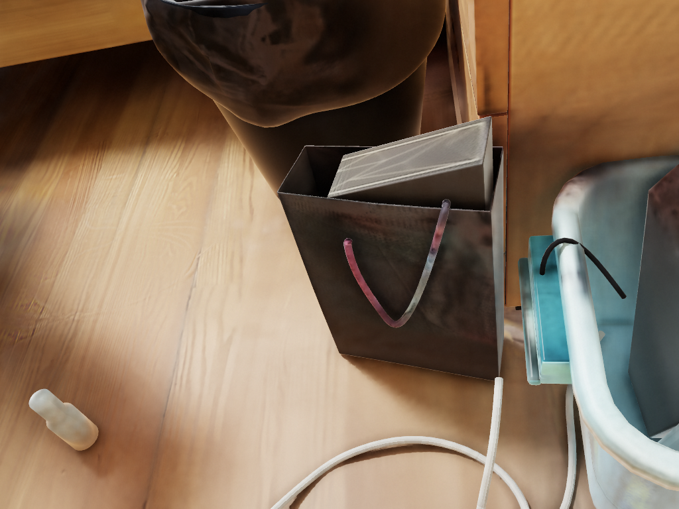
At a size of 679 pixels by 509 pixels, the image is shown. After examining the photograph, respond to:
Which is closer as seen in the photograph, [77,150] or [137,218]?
[137,218]

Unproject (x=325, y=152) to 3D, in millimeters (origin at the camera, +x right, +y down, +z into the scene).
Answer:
(-11, -77, 464)

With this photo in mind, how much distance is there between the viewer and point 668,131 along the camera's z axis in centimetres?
42.4

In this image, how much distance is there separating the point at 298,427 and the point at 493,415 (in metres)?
0.191

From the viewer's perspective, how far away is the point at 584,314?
371mm

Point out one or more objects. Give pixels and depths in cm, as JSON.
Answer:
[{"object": "black gift bag", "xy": [432, 309], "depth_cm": 49.1}, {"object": "small white bottle", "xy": [67, 422], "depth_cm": 55.4}]

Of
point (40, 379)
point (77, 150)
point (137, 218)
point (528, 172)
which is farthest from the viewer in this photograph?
point (77, 150)

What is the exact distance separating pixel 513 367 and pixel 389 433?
12.6cm

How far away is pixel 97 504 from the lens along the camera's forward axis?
0.547m

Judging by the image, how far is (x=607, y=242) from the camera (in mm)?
490

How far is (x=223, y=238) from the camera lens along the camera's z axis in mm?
732

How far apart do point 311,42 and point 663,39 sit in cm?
25.0

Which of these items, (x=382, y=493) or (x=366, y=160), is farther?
(x=382, y=493)

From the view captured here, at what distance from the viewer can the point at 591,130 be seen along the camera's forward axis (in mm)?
426

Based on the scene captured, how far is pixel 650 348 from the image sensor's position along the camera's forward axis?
1.547 ft

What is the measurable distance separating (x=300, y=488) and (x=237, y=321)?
19.8cm

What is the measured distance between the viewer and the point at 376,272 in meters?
0.474

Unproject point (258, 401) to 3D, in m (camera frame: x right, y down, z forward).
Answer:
(-0.076, 0.138, 0.583)
